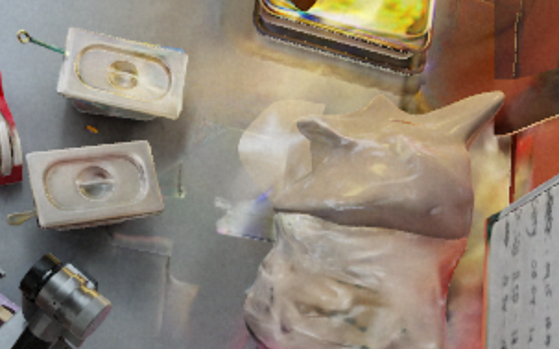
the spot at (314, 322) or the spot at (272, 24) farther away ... spot at (272, 24)
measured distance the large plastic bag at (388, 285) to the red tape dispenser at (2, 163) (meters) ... 0.6
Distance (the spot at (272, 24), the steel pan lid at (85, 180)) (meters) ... 0.5
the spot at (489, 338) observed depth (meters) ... 1.6
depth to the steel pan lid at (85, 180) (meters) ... 1.7
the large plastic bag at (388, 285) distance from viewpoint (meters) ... 1.7
